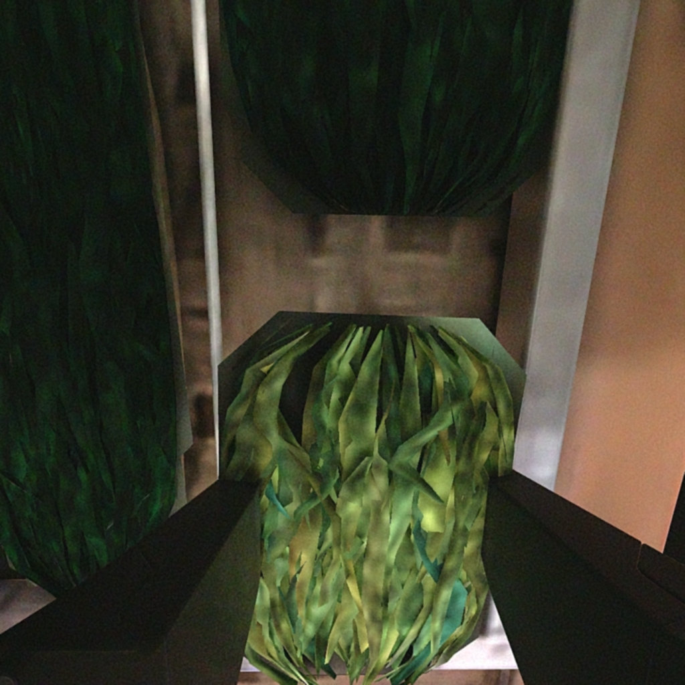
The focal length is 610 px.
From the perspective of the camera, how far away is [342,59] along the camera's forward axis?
0.328 ft

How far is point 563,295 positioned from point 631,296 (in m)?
0.030

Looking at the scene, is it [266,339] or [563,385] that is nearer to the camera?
[266,339]

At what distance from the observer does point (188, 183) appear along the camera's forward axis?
0.128m

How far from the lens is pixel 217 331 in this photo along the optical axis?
116mm

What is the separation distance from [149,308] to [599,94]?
0.296 feet

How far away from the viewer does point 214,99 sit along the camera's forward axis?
0.123m

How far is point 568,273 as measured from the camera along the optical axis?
11.5 cm

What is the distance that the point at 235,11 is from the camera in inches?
3.89

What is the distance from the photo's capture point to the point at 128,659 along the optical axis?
4.9cm

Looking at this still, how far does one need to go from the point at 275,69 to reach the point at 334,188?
2.1 cm

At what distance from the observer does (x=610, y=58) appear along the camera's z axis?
0.102 m

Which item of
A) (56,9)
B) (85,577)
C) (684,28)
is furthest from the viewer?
(85,577)

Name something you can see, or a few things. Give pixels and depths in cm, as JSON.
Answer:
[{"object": "light green seaweed handful", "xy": [443, 399], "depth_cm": 9.1}]

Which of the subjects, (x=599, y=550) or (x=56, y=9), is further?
(x=56, y=9)

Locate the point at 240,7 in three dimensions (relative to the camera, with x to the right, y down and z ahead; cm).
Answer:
(-1.7, -5.4, 9.9)

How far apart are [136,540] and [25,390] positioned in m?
0.041

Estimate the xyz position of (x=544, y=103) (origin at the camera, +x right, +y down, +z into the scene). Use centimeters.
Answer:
(3.5, -4.1, 10.5)
